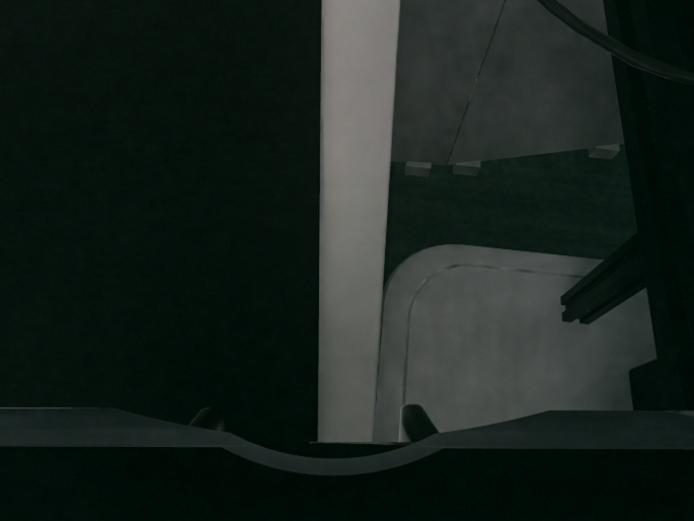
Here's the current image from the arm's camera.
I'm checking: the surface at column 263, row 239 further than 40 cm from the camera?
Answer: no
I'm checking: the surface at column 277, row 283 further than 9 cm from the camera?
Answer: yes
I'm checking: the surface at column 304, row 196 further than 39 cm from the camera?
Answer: no
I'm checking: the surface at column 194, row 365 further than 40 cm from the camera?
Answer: no
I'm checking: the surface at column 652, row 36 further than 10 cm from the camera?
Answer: yes
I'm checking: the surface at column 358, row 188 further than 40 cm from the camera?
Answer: no
